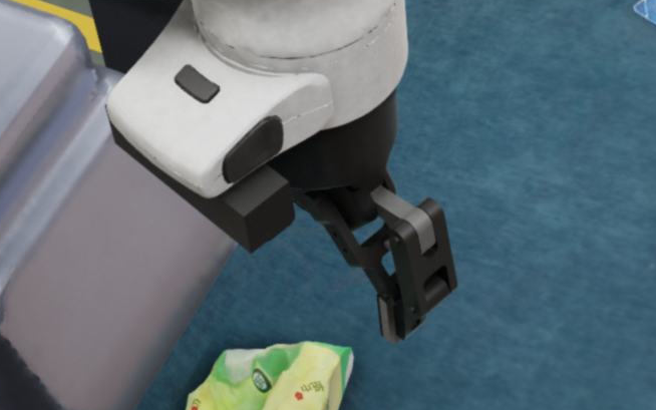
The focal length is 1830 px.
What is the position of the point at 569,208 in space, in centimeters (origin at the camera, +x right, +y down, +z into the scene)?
(16.9, 0.2, 128.8)

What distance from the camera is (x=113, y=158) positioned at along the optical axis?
4.677 feet

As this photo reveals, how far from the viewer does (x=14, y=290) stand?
1.35m

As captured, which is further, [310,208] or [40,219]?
[40,219]

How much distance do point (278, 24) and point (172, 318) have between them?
31.47 inches

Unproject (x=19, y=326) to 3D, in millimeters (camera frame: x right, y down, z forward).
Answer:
(-228, 90, 1358)

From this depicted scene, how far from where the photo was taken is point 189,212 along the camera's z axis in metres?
1.50

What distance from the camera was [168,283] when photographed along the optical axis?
1.49 metres

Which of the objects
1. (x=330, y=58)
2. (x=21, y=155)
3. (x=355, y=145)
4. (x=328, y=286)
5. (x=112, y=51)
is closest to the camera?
(x=330, y=58)

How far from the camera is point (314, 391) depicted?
1159 mm

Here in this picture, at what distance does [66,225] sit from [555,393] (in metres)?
0.41

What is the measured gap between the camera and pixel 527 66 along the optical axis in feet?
4.48

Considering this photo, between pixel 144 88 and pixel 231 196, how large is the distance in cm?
5.8

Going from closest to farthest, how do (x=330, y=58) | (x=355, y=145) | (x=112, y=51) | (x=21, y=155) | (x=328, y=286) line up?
(x=330, y=58), (x=355, y=145), (x=328, y=286), (x=21, y=155), (x=112, y=51)

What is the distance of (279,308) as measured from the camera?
4.117 ft

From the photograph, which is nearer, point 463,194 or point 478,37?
point 463,194

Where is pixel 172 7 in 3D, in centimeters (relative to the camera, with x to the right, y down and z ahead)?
(-12.6, -16.0, 148.1)

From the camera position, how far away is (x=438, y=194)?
51.27 inches

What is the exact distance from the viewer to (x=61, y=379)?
55.05 inches

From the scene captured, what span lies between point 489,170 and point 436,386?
182 mm

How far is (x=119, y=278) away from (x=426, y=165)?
27.9 cm

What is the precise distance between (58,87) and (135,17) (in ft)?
0.53

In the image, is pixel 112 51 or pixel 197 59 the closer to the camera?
pixel 197 59
